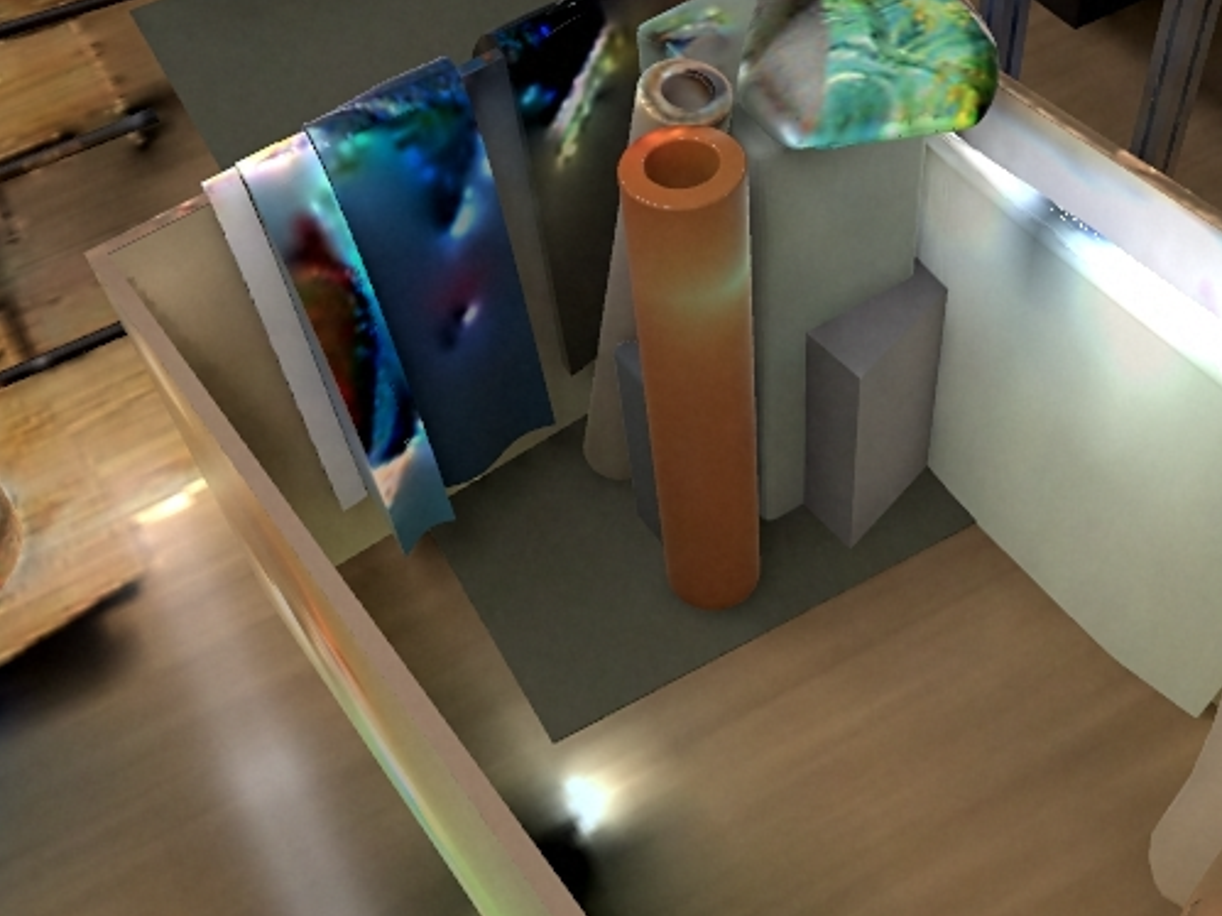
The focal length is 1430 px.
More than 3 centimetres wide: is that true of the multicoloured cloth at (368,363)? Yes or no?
Yes
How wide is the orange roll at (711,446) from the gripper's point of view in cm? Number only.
10
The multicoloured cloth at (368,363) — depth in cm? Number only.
135
